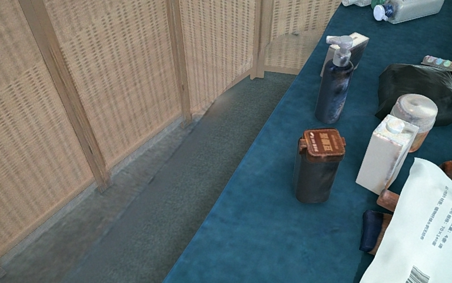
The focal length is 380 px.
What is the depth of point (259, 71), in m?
2.037
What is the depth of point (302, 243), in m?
0.567
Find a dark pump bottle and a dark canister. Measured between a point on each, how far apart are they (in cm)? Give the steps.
Dark pump bottle: at (341, 75), depth ~ 66.0 cm
Dark canister: at (323, 142), depth ~ 54.4 cm
Offset in the image plane ~ 13.1 cm
Depth offset = 66.0 - 54.4 = 11.6 cm
Total distance = sqrt(offset in the image plane**2 + depth offset**2) = sqrt(13.1**2 + 11.6**2) = 17.5 cm
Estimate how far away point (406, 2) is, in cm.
96.2
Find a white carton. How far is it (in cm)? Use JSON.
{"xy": [393, 142], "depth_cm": 54.2}
